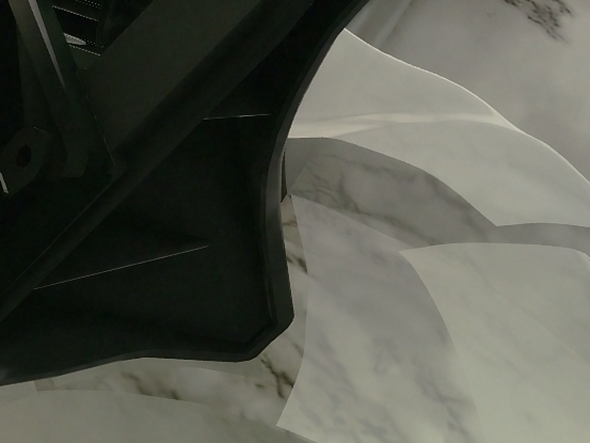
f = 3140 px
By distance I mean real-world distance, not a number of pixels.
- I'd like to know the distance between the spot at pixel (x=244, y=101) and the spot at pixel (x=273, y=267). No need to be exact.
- 0.06 meters.
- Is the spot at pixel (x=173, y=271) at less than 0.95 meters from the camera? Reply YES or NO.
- YES.
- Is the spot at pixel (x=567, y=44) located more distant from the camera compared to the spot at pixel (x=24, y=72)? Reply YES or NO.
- YES.
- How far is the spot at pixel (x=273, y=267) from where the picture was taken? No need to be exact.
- 0.51 meters.
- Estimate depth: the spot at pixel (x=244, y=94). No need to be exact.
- 0.45 meters.
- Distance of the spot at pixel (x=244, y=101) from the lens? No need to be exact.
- 0.45 meters.
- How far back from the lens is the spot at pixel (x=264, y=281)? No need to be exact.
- 0.52 meters.
